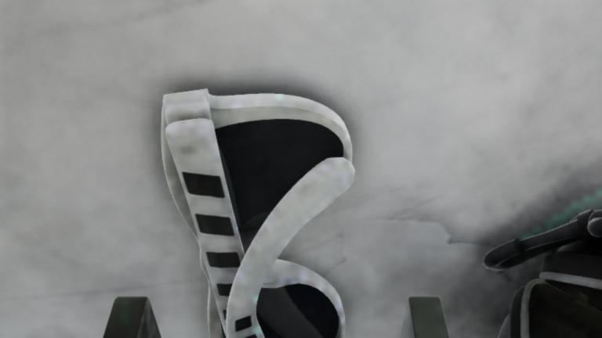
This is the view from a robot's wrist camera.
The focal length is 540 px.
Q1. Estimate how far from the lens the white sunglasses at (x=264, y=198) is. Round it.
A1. 14 cm

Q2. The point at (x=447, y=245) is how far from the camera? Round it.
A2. 16 cm

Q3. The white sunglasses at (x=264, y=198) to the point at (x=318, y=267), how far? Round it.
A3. 4 cm

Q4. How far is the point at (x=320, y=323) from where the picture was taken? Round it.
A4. 18 cm

